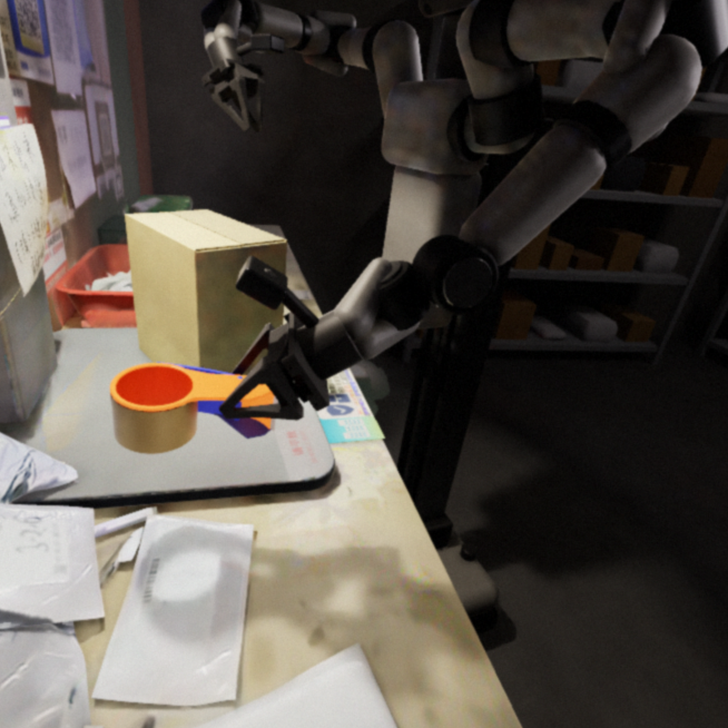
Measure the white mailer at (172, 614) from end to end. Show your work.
Actual size ≈ 18.8 cm
Endpoints: (162, 704), (183, 516)
Apparent size = √((183 − 162)² + (704 − 516)²) = 189 px
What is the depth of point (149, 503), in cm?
58.2
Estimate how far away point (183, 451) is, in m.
0.648
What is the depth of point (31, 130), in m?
0.681
